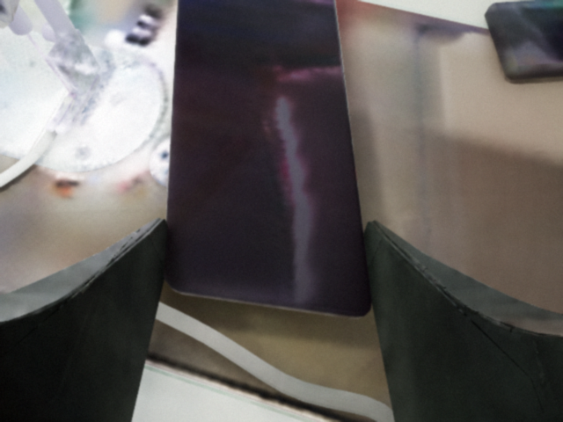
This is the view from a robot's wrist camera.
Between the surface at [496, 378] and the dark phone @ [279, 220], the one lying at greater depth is the dark phone @ [279, 220].
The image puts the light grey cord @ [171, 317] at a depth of 14.0 cm.
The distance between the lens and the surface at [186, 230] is 14.6 cm.
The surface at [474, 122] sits 17.3 cm from the camera.
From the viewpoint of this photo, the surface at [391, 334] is 11.9 cm away.
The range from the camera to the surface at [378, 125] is 17.3 cm.
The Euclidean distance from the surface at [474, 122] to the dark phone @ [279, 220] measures 9.4 cm.
